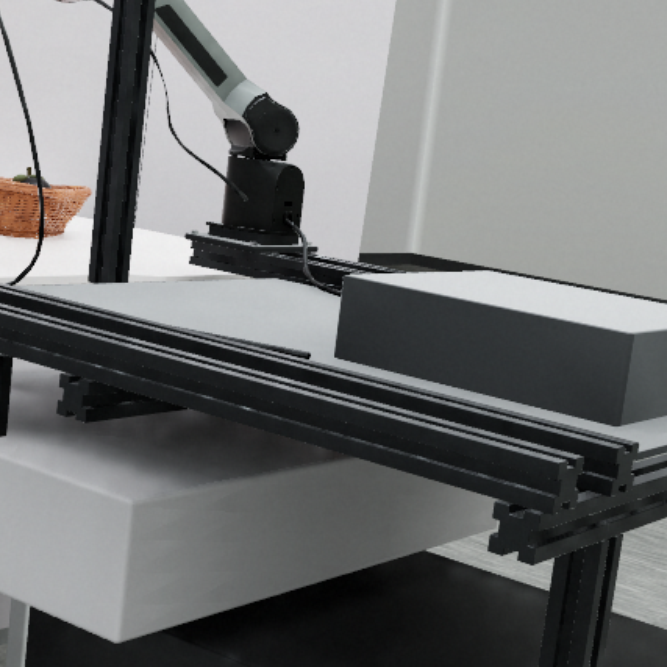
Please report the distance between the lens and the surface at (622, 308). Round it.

4 feet

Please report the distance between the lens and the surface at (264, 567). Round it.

4 feet

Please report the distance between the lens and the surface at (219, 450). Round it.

4 feet

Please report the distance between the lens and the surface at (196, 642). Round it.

4 feet

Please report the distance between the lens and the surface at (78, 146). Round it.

8 feet

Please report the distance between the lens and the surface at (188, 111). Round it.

8 feet

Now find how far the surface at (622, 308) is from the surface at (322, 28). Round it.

5 feet

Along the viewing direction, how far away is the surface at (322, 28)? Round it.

8 feet

